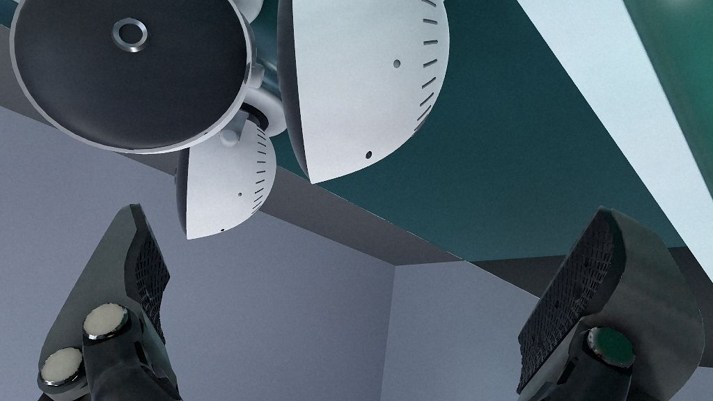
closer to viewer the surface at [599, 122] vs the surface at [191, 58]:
The surface at [191, 58].
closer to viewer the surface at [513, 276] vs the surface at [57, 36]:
The surface at [57, 36].
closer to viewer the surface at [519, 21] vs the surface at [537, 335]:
The surface at [537, 335].
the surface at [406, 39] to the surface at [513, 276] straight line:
82.4 centimetres.
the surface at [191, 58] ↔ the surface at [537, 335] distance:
20.0 centimetres.
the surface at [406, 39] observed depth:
17.0 centimetres.
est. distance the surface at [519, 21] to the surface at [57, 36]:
26.7 centimetres.
